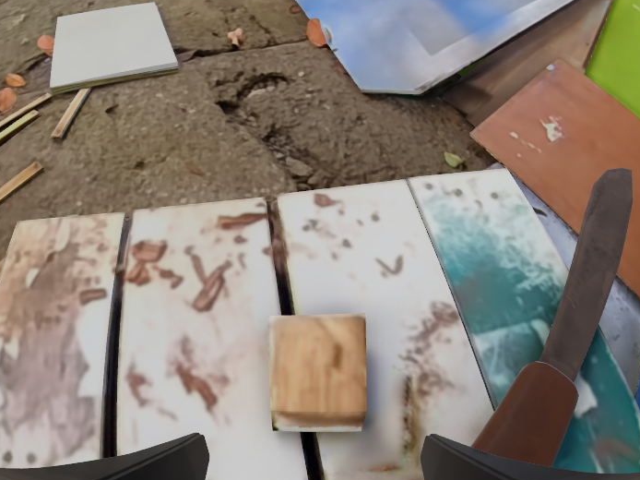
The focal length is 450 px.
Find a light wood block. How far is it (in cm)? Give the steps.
Location: (306, 348)
Opposite edges: (269, 372), (366, 372)
Span in the image = 366 − 269 = 97 px
Physical span ≈ 3.9 cm
Depth = focal length × physical span ÷ span in the image = 450 × 3.9 ÷ 97 = 18.1 cm
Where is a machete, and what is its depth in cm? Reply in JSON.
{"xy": [519, 432], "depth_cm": 14.5}
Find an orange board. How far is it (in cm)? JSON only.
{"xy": [563, 153], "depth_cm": 75.7}
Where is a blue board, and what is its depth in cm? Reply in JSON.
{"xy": [381, 20], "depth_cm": 99.8}
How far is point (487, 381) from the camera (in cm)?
19.0
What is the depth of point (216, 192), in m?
0.69
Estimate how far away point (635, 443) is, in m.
0.16
